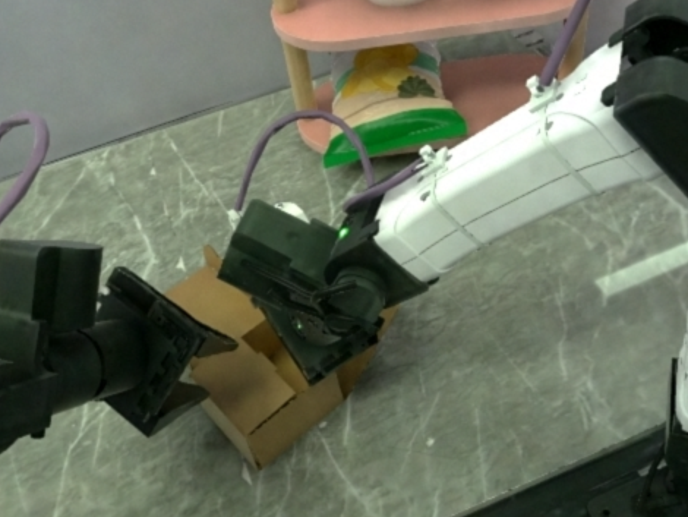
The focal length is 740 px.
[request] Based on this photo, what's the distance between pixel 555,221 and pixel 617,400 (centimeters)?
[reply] roughly 24.5 cm
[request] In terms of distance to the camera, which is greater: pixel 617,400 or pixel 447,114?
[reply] pixel 447,114
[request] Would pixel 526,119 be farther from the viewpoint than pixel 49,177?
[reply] no
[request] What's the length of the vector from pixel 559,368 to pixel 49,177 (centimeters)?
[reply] roughly 75.3 cm
